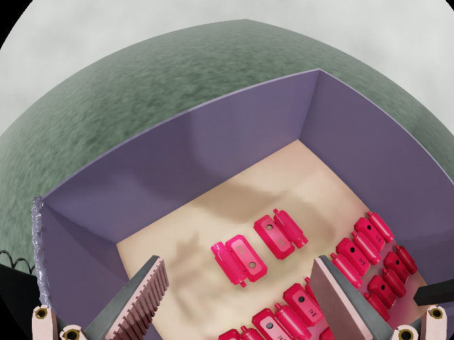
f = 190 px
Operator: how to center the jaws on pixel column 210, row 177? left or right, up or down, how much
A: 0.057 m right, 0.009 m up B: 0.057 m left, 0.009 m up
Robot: B
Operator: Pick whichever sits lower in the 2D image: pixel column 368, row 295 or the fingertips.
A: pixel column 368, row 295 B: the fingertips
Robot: A
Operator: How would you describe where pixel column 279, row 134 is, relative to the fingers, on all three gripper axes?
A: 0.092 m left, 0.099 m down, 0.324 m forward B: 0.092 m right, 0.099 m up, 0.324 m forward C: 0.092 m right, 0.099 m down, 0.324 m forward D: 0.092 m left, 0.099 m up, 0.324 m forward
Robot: B
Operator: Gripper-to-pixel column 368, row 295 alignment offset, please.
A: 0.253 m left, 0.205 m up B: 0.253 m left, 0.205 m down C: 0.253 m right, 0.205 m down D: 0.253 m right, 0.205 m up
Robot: C
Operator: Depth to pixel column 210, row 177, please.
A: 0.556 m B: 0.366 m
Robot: B
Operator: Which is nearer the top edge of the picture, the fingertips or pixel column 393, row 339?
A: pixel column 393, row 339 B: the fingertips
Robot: B
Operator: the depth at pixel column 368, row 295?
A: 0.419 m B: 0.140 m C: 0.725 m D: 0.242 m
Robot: D
